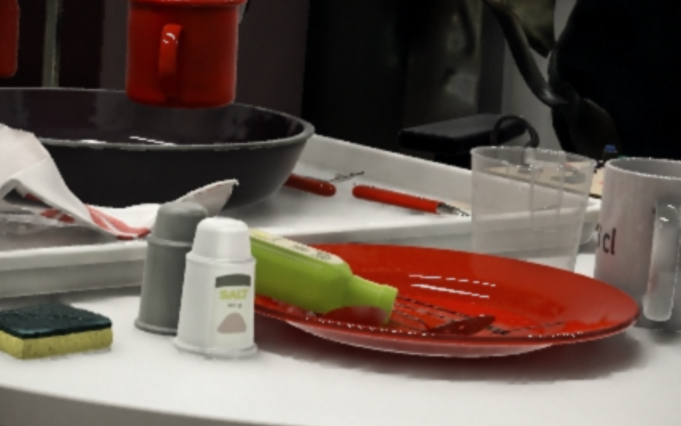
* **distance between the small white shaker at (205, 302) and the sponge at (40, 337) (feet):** 0.3
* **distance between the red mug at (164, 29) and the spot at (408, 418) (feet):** 1.8
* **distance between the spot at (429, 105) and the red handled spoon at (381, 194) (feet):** 4.0
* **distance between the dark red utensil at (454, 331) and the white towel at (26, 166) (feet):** 1.1
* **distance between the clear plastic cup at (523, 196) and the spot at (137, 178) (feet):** 0.9
